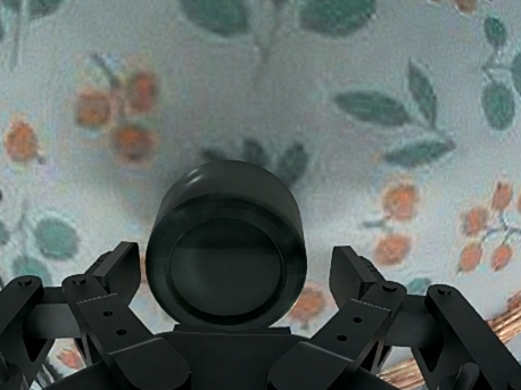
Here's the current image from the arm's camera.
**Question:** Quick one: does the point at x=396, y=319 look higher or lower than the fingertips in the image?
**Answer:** lower

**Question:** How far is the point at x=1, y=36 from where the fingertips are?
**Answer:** 18.5 cm

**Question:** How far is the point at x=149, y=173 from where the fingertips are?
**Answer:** 6.3 cm

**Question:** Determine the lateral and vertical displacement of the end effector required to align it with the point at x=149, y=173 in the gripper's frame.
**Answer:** 4.5 cm to the left / 3.5 cm up

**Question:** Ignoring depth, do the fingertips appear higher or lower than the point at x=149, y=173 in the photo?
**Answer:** lower

